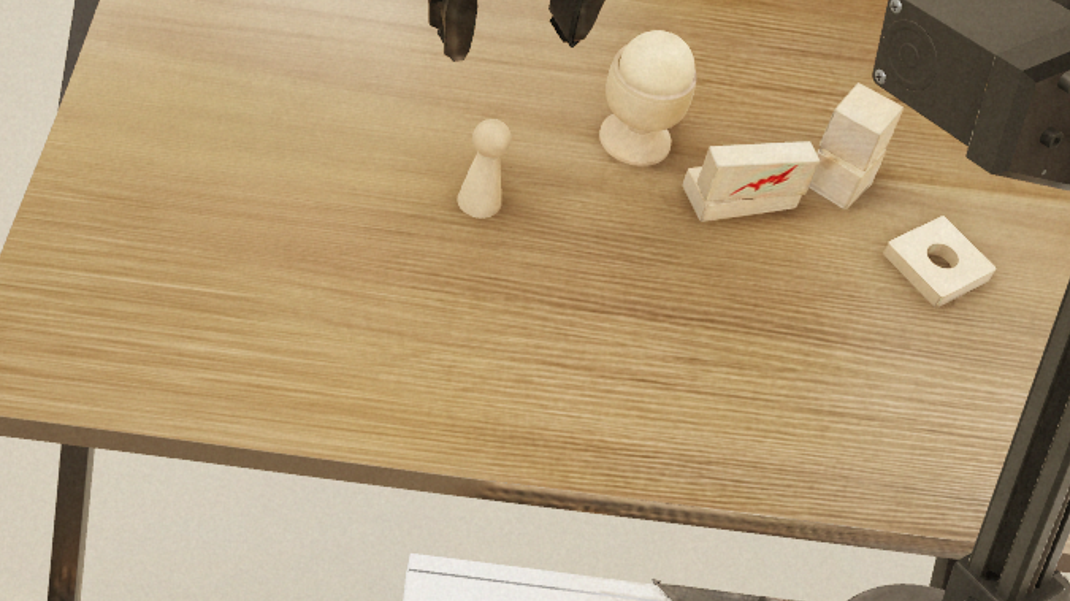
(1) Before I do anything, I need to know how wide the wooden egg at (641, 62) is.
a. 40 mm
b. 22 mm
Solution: a. 40 mm
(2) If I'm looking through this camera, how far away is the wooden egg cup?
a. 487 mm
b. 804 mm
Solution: b. 804 mm
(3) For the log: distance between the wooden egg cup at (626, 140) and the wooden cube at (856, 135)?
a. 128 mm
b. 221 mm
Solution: a. 128 mm
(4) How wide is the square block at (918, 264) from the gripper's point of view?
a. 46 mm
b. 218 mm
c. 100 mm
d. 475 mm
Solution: a. 46 mm
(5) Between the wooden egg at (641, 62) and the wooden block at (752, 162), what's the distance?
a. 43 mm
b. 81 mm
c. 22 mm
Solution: b. 81 mm
